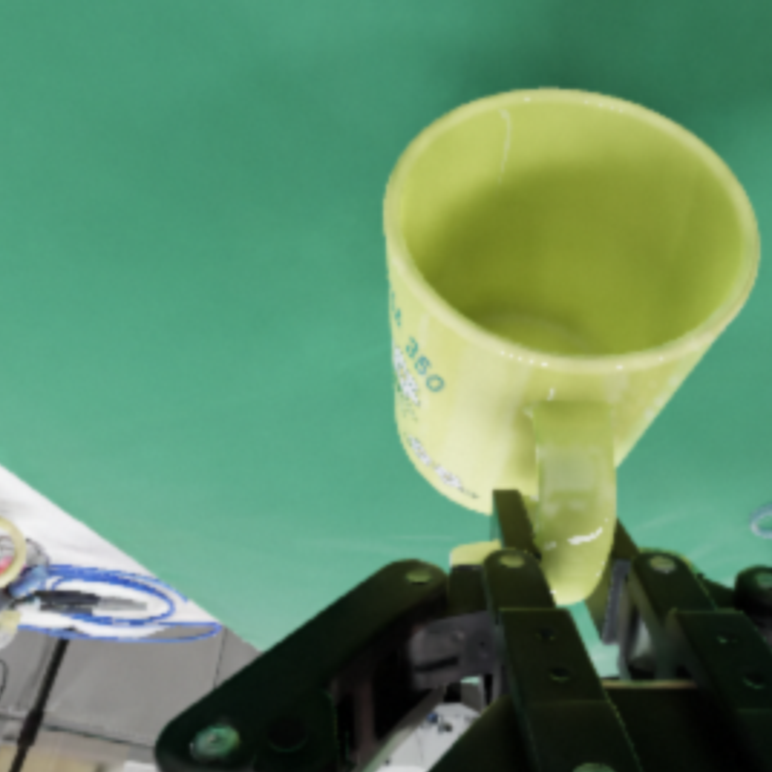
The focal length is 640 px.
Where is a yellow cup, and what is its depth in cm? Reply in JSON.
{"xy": [545, 231], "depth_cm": 20.6}
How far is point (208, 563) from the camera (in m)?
0.603
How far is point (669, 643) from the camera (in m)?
0.103
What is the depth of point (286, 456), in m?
0.431
